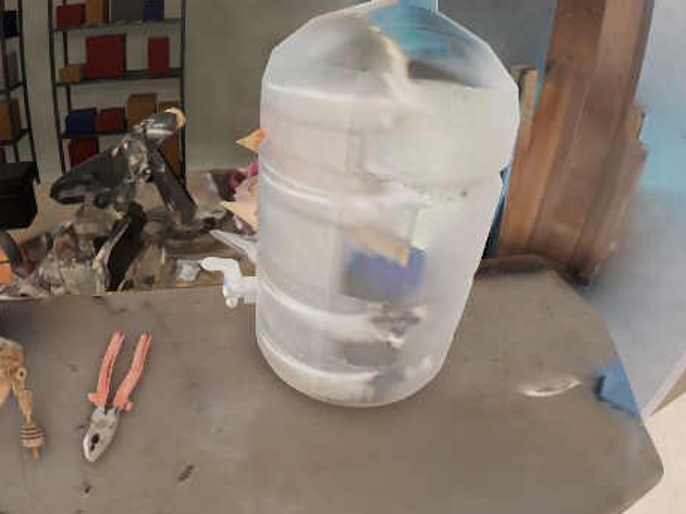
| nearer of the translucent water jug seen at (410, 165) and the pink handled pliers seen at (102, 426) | the translucent water jug |
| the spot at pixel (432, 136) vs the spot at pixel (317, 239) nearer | the spot at pixel (432, 136) |
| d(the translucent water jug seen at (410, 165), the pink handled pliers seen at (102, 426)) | 0.438 m |
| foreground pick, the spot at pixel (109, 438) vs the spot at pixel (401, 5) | the spot at pixel (401, 5) |
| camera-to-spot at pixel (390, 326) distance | 0.432 m |
